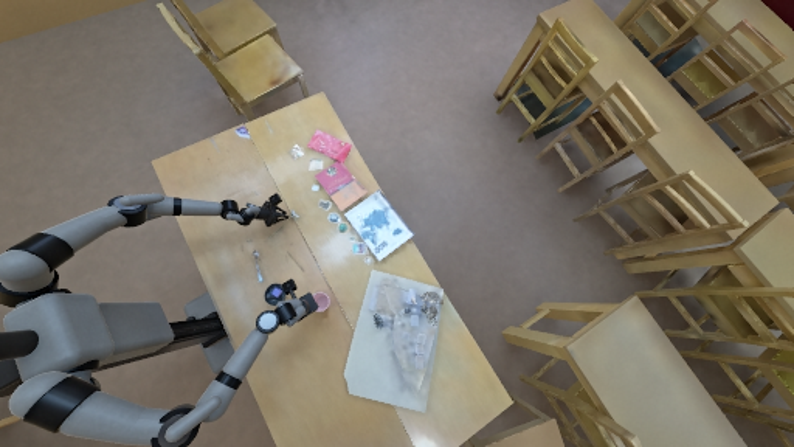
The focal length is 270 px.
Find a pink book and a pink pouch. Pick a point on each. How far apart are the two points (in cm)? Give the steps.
Pink book: pixel (341, 188), depth ≈ 134.2 cm
Pink pouch: pixel (324, 143), depth ≈ 140.7 cm
Offset across the image ≈ 25.9 cm
Depth offset = 140.7 - 134.2 = 6.5 cm
Straight-line distance = sqrt(offset across the image^2 + depth offset^2) = sqrt(25.9^2 + 6.5^2) = 26.7 cm
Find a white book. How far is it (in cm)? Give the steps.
Pixel: (366, 221)
Opposite edges: (362, 201), (396, 248)
Size in pixels = sqrt((396 - 362)^2 + (248 - 201)^2) = 58 px
Actual size ≈ 27.7 cm
Distance = focal length * actual size / size in pixels = 270 * 27.7 / 58 = 128.9 cm
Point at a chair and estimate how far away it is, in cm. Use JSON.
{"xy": [265, 59], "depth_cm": 186.1}
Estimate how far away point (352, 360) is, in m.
1.159
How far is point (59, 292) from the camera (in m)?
0.710
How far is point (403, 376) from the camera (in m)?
1.158
